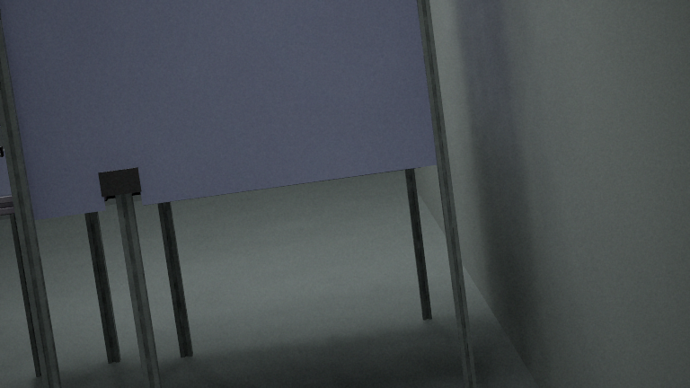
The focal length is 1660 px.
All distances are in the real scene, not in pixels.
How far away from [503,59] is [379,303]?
1.68 m

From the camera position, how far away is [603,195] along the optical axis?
320.0 centimetres

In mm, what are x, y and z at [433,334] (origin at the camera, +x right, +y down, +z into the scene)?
(283, 450, 5298)

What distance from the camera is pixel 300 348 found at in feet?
17.52

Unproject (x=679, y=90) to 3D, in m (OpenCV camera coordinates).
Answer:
(0.498, -0.154, 2.465)

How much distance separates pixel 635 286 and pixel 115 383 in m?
2.58

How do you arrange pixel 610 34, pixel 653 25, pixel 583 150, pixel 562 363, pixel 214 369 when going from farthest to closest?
pixel 214 369 → pixel 562 363 → pixel 583 150 → pixel 610 34 → pixel 653 25

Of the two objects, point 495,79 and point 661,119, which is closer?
point 661,119

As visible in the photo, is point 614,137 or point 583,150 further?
point 583,150

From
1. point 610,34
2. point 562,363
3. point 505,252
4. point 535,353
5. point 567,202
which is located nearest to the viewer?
point 610,34

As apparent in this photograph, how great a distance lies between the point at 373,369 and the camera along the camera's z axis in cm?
497.1

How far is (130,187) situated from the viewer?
414.4 centimetres

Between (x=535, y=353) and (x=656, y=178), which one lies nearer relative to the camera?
(x=656, y=178)

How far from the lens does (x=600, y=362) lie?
3494 mm

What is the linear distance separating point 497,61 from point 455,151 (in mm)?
1528

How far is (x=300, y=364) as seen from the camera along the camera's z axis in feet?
16.89

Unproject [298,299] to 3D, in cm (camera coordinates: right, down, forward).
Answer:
(-17.0, 38.8, 607.9)

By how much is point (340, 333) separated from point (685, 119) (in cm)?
312.1

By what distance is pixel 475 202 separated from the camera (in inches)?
218.25

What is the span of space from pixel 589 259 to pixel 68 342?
112.96 inches

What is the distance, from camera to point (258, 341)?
5513mm

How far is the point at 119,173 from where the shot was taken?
4.14 meters

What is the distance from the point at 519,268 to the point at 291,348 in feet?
3.40
